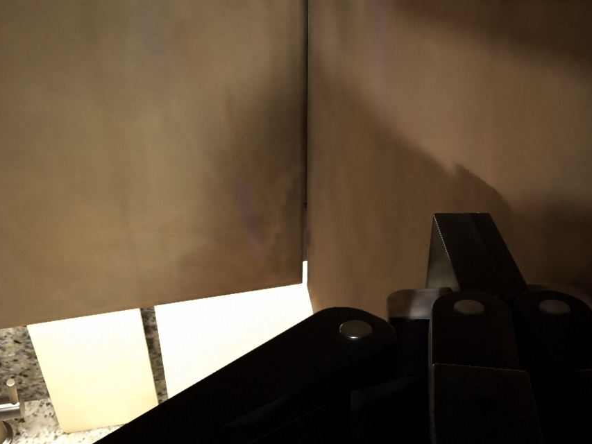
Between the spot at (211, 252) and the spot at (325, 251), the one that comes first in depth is the spot at (325, 251).
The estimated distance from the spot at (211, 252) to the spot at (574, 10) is 41.8 centimeters.
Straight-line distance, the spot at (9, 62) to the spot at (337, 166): 16.8 centimeters.
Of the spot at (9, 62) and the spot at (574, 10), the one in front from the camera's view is the spot at (574, 10).
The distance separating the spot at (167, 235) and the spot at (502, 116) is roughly 36.7 centimeters.
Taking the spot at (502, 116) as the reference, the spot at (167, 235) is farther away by 34.4 centimeters.
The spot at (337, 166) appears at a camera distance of 38.4 centimeters.
